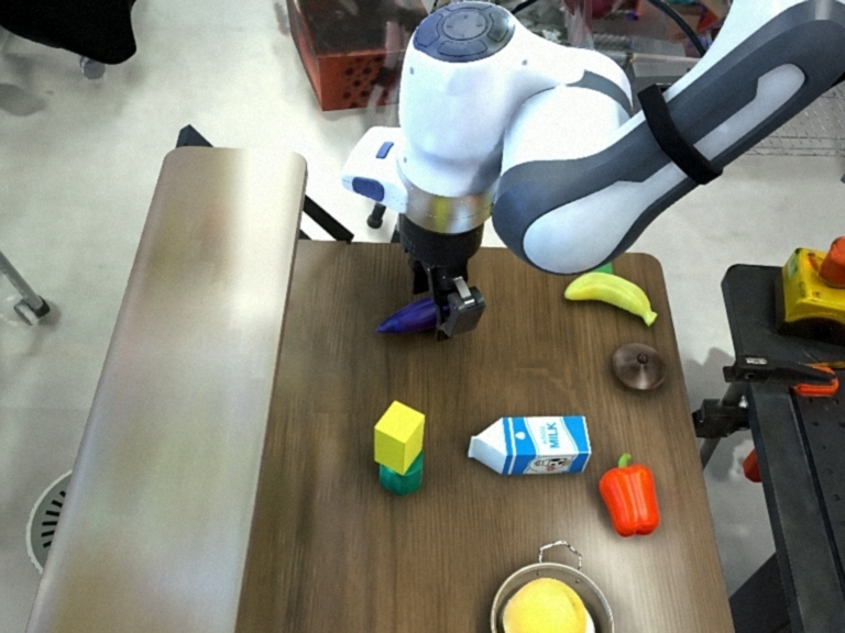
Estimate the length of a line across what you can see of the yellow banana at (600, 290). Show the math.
Real span ≈ 8.3 cm
Opposite edges: (574, 281), (650, 307)
Span in pixels = sqrt((650 - 574)^2 + (307 - 281)^2) = 80 px
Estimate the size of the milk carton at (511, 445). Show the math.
Real span ≈ 10.9 cm
Opposite edges: (469, 447), (589, 443)
Span in pixels = sqrt((589 - 469)^2 + (447 - 443)^2) = 120 px
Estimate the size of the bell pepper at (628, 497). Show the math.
Real span ≈ 7.0 cm
Opposite edges: (622, 456), (634, 535)
Span in pixels = sqrt((634 - 622)^2 + (535 - 456)^2) = 80 px
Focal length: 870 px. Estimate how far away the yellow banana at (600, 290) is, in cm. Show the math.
Distance from the camera = focal length * real span / span in pixels = 870 * 8.3 / 80 = 90.3 cm
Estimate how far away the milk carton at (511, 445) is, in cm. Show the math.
Distance from the camera = focal length * real span / span in pixels = 870 * 10.9 / 120 = 79.0 cm
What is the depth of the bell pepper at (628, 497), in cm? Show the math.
Distance from the camera = focal length * real span / span in pixels = 870 * 7.0 / 80 = 76.1 cm
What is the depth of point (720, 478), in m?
1.590
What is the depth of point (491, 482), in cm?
80.6
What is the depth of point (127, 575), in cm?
60.6
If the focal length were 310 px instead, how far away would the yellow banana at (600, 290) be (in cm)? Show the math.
Distance from the camera = focal length * real span / span in pixels = 310 * 8.3 / 80 = 32.2 cm
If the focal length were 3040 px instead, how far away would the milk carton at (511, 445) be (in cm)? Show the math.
Distance from the camera = focal length * real span / span in pixels = 3040 * 10.9 / 120 = 276.1 cm
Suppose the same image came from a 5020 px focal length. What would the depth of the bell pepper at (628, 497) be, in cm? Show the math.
Distance from the camera = focal length * real span / span in pixels = 5020 * 7.0 / 80 = 439.2 cm
